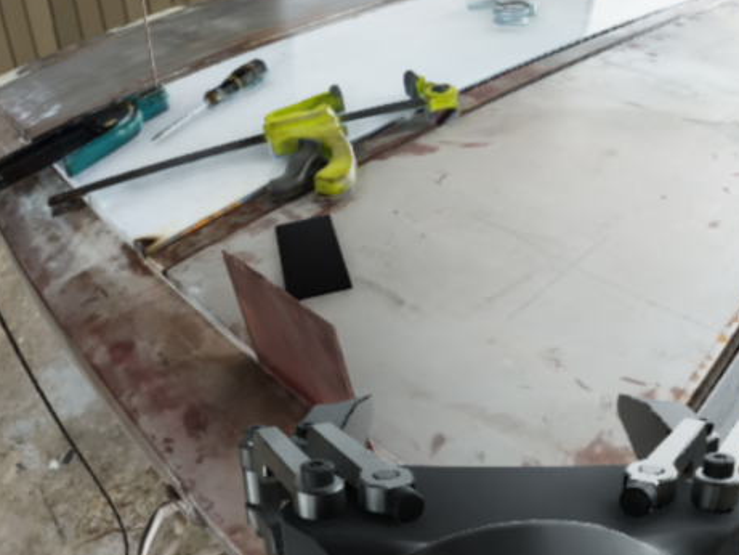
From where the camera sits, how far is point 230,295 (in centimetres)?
51.0

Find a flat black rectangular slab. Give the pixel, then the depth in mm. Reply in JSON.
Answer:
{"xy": [318, 257], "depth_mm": 532}

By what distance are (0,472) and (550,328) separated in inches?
69.04

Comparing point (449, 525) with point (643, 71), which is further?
point (643, 71)

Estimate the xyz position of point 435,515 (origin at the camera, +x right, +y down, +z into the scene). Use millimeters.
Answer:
(11, 45, 114)

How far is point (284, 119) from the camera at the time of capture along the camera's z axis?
0.692 meters

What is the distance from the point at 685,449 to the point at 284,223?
0.488 m

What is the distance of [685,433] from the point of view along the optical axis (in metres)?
0.129

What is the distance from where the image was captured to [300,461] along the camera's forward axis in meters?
0.128

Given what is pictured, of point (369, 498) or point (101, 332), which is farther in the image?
point (101, 332)

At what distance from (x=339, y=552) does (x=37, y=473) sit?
182.4 cm

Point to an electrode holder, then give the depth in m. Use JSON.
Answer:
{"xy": [101, 132], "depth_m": 0.755}

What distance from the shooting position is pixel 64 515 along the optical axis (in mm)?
1476

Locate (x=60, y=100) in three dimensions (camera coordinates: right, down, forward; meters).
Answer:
(-0.530, -0.290, 0.974)

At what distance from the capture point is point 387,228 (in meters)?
0.562

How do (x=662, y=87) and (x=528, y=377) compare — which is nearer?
(x=528, y=377)

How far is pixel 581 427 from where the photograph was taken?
1.211 feet

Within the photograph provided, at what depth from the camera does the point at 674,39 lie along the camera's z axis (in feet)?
3.136

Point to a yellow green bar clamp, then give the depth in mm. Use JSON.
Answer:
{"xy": [303, 129], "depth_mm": 677}

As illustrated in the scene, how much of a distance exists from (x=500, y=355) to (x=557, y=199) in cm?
21.2
